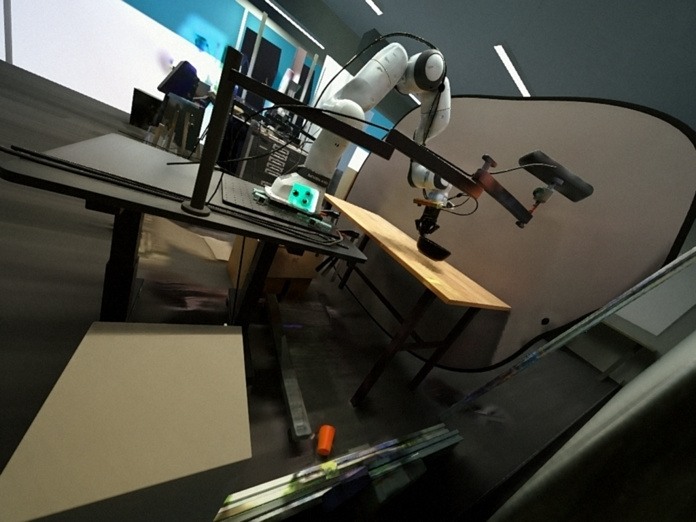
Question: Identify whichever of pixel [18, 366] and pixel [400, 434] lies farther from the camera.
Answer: Pixel [400, 434].

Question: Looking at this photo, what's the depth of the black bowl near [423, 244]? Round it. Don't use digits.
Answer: One hundred five centimetres.

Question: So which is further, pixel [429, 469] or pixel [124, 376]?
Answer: Pixel [429, 469].

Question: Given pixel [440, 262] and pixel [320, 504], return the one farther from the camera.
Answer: Pixel [440, 262].

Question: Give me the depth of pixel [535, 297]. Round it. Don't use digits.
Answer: One hundred eight centimetres.

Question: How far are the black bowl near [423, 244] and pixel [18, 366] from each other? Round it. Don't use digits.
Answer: One hundred forty-five centimetres.

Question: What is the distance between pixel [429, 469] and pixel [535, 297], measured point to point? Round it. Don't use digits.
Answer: Ninety-one centimetres.

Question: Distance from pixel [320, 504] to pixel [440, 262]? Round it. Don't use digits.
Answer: One hundred fifteen centimetres.

